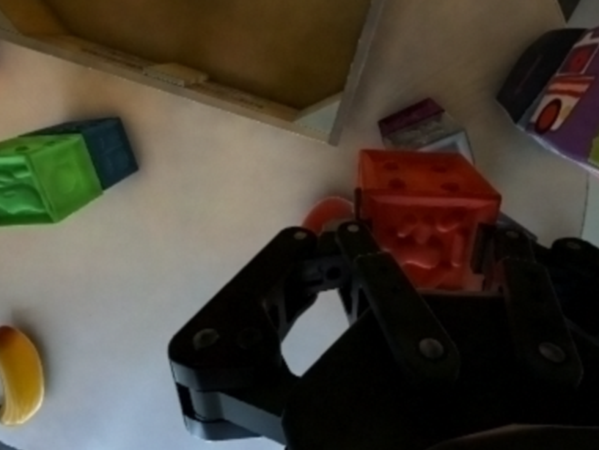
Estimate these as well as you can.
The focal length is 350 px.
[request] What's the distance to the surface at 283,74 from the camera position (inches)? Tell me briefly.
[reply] The surface at 283,74 sits about 11.9 in away.
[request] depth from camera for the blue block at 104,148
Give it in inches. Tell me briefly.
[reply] The blue block at 104,148 sits about 13.1 in away.
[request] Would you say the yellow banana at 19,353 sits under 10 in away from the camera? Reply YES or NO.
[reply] NO.
